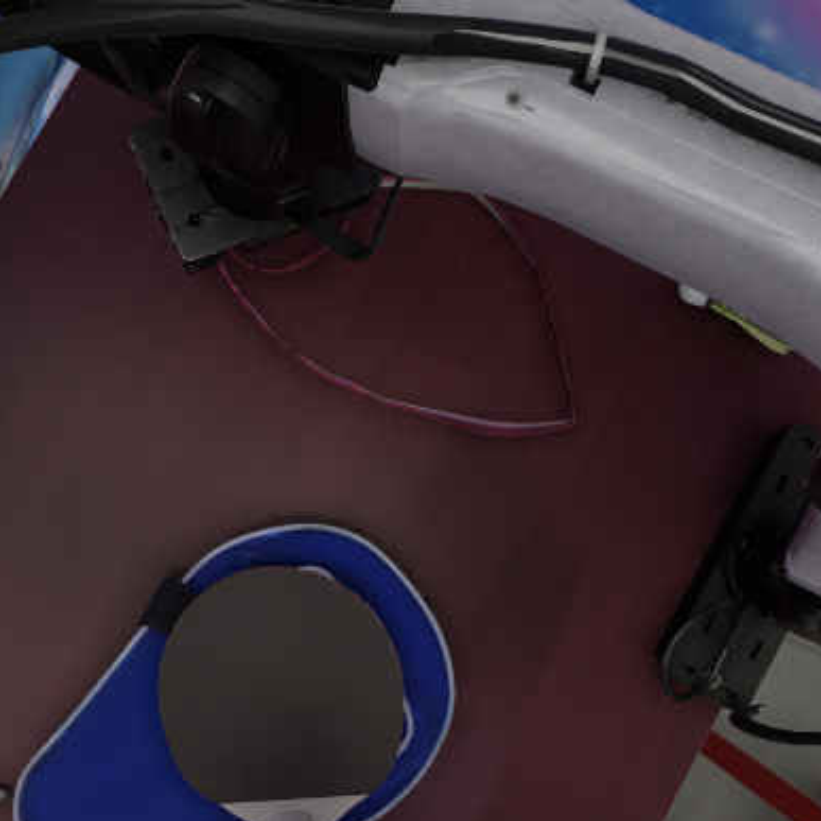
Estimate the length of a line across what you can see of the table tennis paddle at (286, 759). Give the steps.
True size ≈ 13.8 cm
Endpoints: (222, 806), (402, 677)
Size in pixels = √((402 - 222)² + (806 - 677)²) = 221 px
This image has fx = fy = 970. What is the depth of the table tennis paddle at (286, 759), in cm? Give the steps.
Distance = focal length · true size / size in pixels = 970 · 13.8 / 221 = 60.6 cm
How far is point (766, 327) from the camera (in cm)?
28.6
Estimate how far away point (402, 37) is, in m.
0.242
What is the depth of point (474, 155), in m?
0.273
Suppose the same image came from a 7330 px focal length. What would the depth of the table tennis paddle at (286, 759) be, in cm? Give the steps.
Distance = focal length · true size / size in pixels = 7330 · 13.8 / 221 = 457.7 cm
